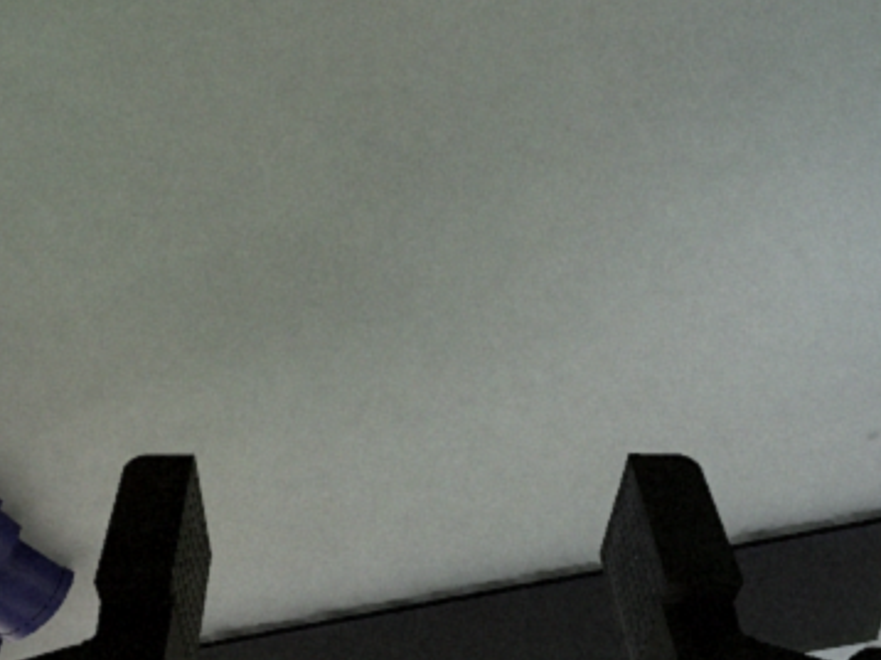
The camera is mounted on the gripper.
Please tell me the depth of the spot at (498,611) as seen from the camera. Tell me briefly. The camera is 24.1 cm from the spot at (498,611).
From the tips of the fingers, how far is it to the spot at (82,360)? Tell me briefly. Roughly 10.1 cm.
Advance the TCP 17 cm along its approach direction: would it remain short of the spot at (99,35)? Yes or no? no
Looking at the image, does the spot at (498,611) sit to the right of the end effector? Yes or no? yes
teleop check: sideways distance from claw to the spot at (99,35)? Tell me briefly. About 4.6 cm left, I think.
